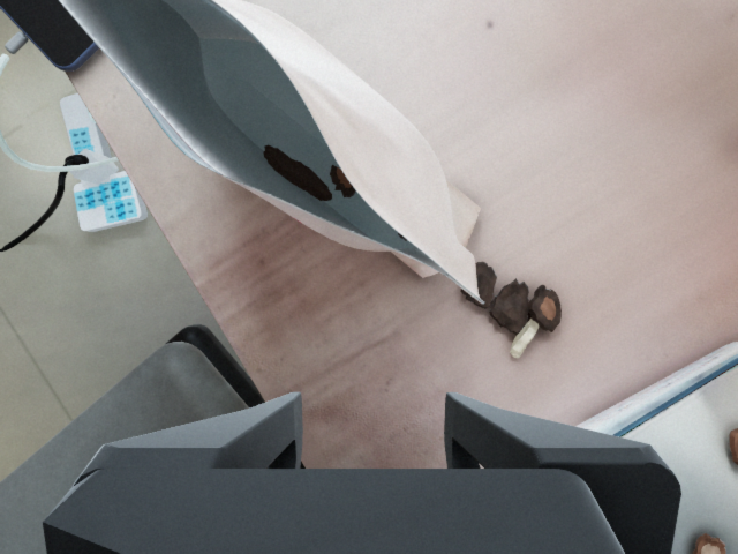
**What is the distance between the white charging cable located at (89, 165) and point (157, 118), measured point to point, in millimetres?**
502

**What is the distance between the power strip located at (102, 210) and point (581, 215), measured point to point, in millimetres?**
786

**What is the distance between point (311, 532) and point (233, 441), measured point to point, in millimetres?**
24

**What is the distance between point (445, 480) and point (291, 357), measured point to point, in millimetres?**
316

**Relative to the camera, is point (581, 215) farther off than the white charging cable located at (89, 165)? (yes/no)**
no

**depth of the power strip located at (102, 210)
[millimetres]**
953

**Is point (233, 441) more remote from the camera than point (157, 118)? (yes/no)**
no

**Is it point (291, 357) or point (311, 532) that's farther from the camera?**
point (291, 357)

